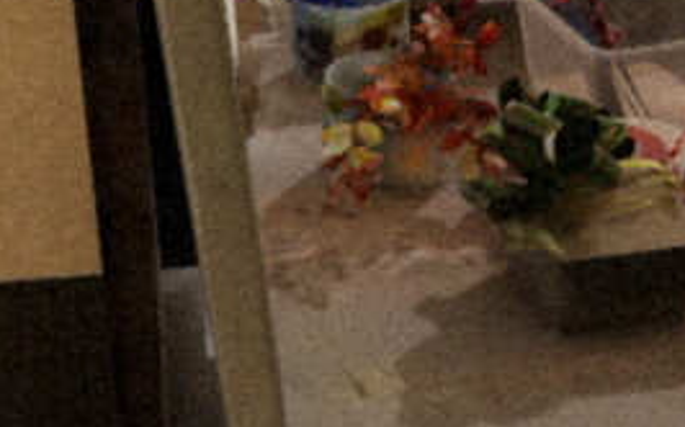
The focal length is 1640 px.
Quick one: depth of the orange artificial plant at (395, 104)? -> The camera is 100.9 cm from the orange artificial plant at (395, 104).
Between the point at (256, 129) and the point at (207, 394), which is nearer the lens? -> the point at (256, 129)
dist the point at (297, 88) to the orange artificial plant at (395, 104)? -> Roughly 25.2 cm in a straight line.
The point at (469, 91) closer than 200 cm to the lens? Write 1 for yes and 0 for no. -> 1
